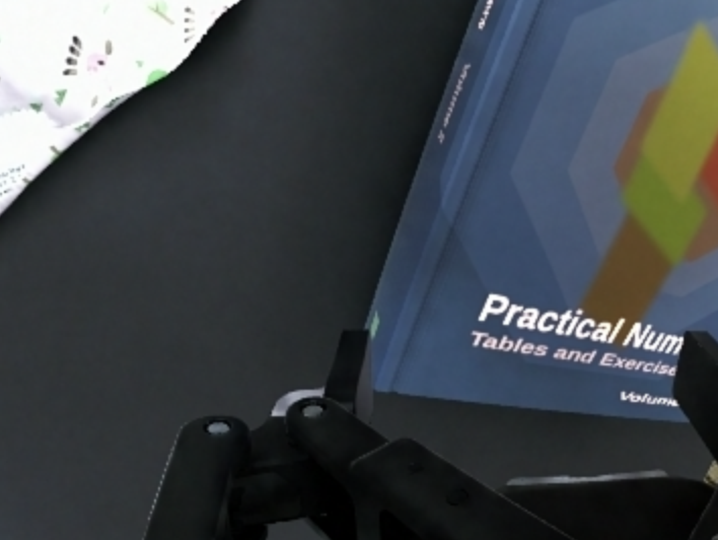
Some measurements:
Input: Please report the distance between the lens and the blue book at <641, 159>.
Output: 19.5 centimeters
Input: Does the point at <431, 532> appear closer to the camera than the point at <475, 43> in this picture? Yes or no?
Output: Yes
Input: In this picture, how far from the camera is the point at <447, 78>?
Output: 21.9 centimeters
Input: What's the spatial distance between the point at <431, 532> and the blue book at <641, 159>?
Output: 16.8 centimeters
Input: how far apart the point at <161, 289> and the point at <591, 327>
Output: 18.8 centimeters
